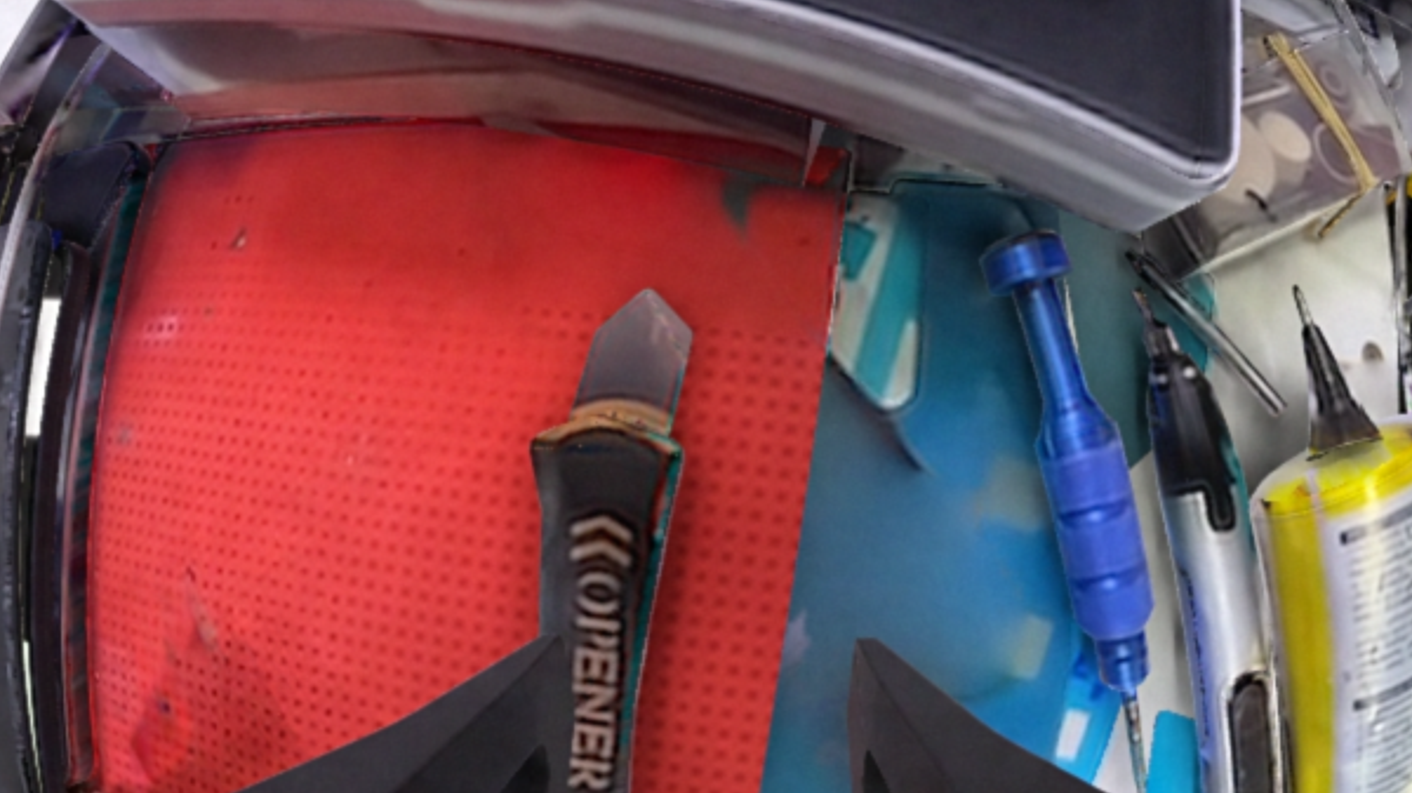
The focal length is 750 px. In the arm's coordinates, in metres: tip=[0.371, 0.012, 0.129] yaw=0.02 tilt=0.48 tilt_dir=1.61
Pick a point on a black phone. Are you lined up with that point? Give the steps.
Black phone: at (69, 290)
Where the gripper would land: (720, 635)
Offset right in the image ≈ -0.153 m
Offset up in the image ≈ 0.072 m
Image right, in the arm's axes = (cos(yaw), sin(yaw)) = (cos(0.02), sin(0.02)) = (1.000, 0.020)
Image up, in the arm's axes = (-sin(yaw), cos(yaw)) = (-0.020, 1.000)
Move = offset right · image right + offset up · image up = -0.153 · (1.000, 0.020) + 0.072 · (-0.020, 1.000) = (-0.154, 0.069) m
Goal = tip + move = (0.371, 0.012) + (-0.154, 0.069) = (0.217, 0.081) m
Length of the move = √((-0.154)² + 0.069²) = 0.169 m
Lined up (within 0.02 m)? 0.169 ≥ 0.02, so no
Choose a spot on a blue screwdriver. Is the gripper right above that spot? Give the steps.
Blue screwdriver: at (1083, 431)
Where the gripper would land: (720, 635)
Offset right in the image ≈ 0.062 m
Offset up in the image ≈ 0.035 m
Image right, in the arm's axes = (cos(yaw), sin(yaw)) = (cos(0.02), sin(0.02)) = (1.000, 0.020)
Image up, in the arm's axes = (-sin(yaw), cos(yaw)) = (-0.020, 1.000)
Move = offset right · image right + offset up · image up = 0.062 · (1.000, 0.020) + 0.035 · (-0.020, 1.000) = (0.061, 0.036) m
Goal = tip + move = (0.371, 0.012) + (0.061, 0.036) = (0.432, 0.048) m
Length of the move = √(0.061² + 0.036²) = 0.071 m
Lined up (within 0.02 m)? 0.071 ≥ 0.02, so no
